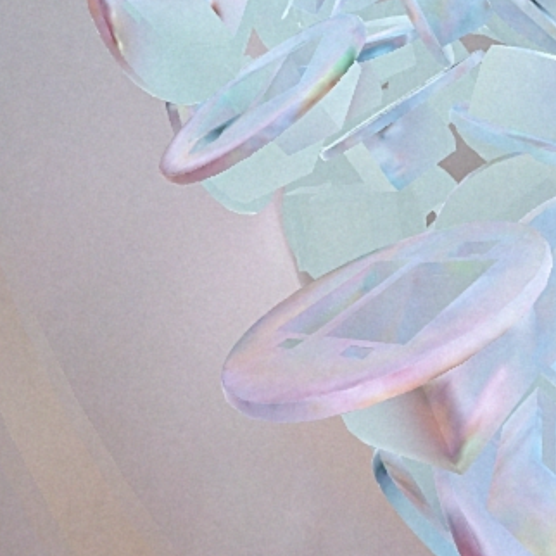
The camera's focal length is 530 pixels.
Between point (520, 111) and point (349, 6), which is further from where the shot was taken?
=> Point (349, 6).
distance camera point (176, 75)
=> ~8.3 centimetres.
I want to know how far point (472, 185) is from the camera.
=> ~6.4 centimetres.
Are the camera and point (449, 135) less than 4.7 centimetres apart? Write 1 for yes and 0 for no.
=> 0
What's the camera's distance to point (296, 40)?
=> ~7.8 centimetres.
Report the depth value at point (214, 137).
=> ~7.2 centimetres.
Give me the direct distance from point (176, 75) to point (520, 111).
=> ~5.2 centimetres.
